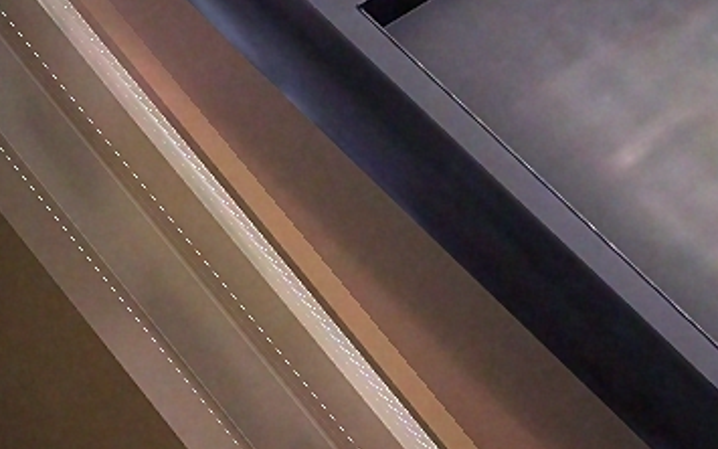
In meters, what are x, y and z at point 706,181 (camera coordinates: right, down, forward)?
(0.034, -0.004, 0.478)

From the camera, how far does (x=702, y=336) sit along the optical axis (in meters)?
0.461

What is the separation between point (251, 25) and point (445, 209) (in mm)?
31

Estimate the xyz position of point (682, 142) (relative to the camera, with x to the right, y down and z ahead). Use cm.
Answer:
(3.2, -0.8, 48.1)

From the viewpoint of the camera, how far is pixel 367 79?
1.580 ft

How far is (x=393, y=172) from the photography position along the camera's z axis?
0.484m

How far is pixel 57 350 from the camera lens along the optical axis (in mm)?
570

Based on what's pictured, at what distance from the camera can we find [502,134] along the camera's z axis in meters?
0.482

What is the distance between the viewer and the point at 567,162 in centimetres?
48.0

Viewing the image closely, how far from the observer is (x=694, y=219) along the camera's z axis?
475 mm

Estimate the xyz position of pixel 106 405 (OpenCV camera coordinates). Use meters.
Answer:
(-0.029, 0.021, 0.563)

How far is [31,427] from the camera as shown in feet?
1.953

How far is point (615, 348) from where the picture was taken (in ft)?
1.522

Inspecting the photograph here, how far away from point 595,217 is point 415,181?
1.9 centimetres
